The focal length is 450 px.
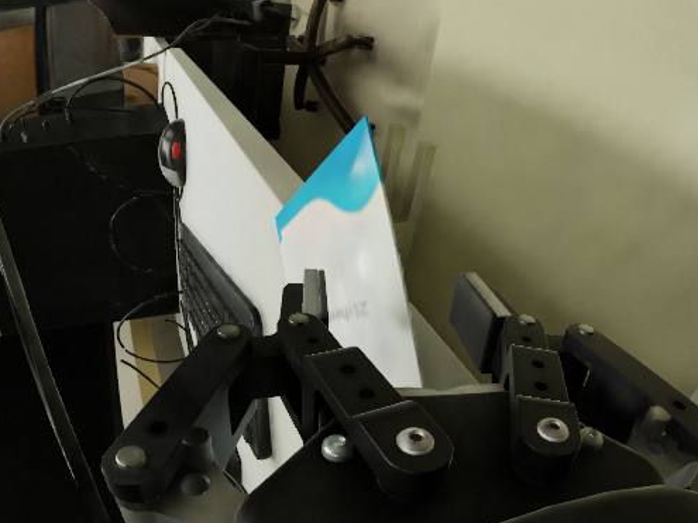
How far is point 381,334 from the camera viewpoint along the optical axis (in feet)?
0.586

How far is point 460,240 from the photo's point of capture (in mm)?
1204

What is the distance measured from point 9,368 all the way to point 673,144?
4.275 feet

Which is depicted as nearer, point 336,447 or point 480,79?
point 336,447

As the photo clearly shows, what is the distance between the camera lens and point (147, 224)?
2.918 feet

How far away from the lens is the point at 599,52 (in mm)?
730

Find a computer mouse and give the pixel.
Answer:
(171, 167)

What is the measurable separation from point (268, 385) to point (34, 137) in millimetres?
912

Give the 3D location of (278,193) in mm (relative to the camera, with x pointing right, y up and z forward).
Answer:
(-47, 46, 298)

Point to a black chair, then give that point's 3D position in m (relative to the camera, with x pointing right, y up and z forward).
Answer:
(127, 13), at (-0.618, 0.710, 1.038)

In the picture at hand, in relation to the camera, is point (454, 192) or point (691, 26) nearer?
point (691, 26)

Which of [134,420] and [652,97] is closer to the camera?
[134,420]

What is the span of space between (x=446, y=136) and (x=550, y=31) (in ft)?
1.427

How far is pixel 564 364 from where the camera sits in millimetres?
121

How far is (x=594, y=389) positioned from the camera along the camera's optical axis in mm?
110

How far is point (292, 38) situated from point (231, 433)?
1.935 m

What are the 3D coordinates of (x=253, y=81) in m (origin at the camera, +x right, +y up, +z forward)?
(-0.296, 0.568, 1.316)

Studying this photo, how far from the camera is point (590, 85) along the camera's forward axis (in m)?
0.770

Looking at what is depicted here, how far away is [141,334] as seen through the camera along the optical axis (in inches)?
44.72
